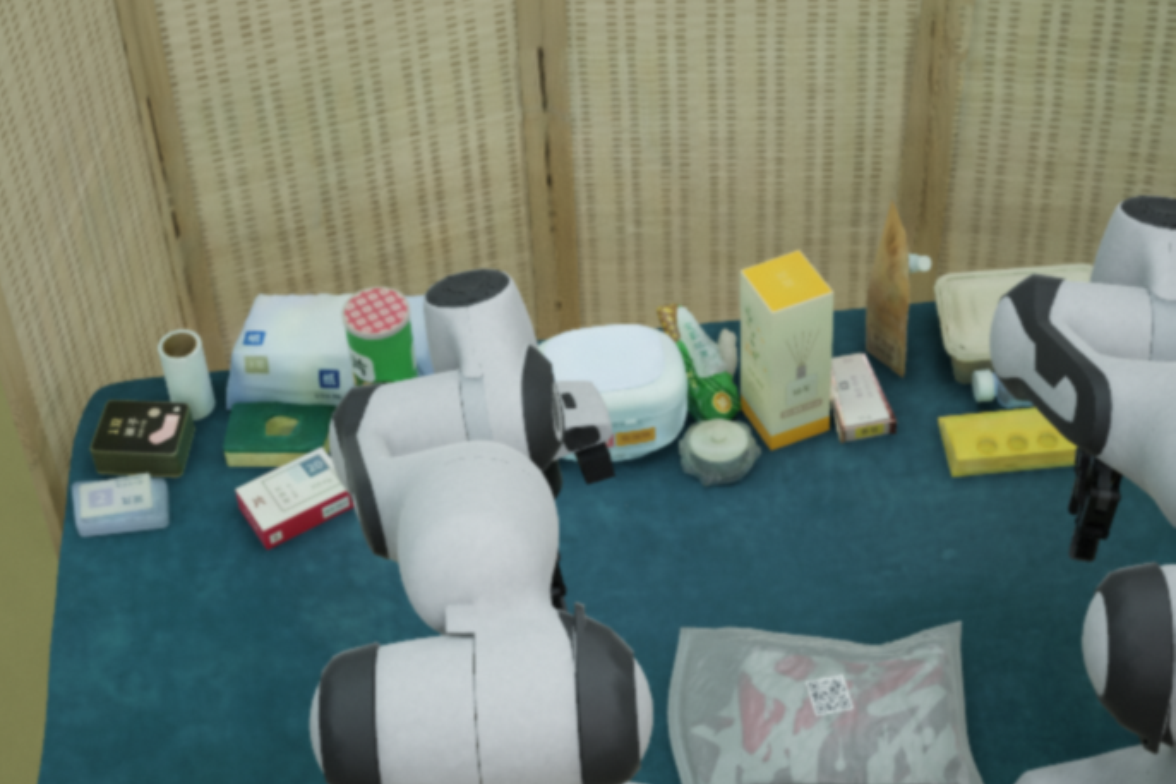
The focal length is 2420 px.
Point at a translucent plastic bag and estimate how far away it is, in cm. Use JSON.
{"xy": [888, 750], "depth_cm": 224.2}
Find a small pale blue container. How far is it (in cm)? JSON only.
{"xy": [119, 513], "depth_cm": 254.6}
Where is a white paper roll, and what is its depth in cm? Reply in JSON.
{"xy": [191, 364], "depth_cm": 260.6}
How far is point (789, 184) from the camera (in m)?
3.181
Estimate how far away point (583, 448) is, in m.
2.026
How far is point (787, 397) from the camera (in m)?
2.525
